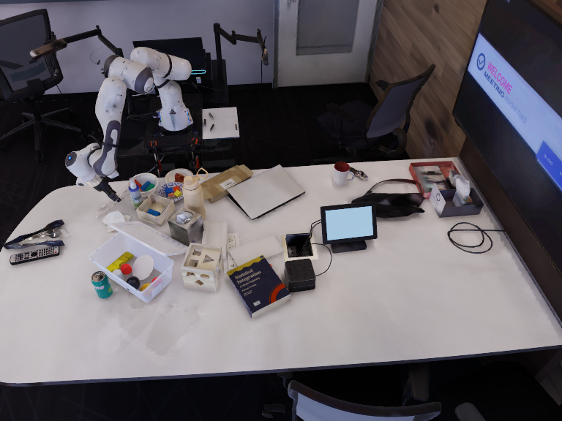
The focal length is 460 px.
Determine whether the chair @ <343, 126> is located at a distance greater than 220 cm from the camera.
Yes
please estimate depth for the wooden shape sorter cube @ <198, 272>
In cm, please. Number only.
187
Tell me the distance between the spot at pixel <15, 218> and the tissue box @ <183, 226>. In cm, please. Number only.
189
How far are the chair @ <343, 126> and the black tablet stand @ <361, 223> from each other (cm)? Number only.
140
camera to the spot at pixel <92, 264> distance pls
In cm, please. Number only.
204
What is the Euclidean distance between the black shoulder bag @ <410, 204> and the wooden shape sorter cube @ <198, 272> (cm)? Number only.
111
How far away from the viewer does the black tablet stand @ <361, 223> sit (cm)? Number only.
209
Give me the range from the camera to the white board @ <221, 119>. In cm, please. Number only.
260
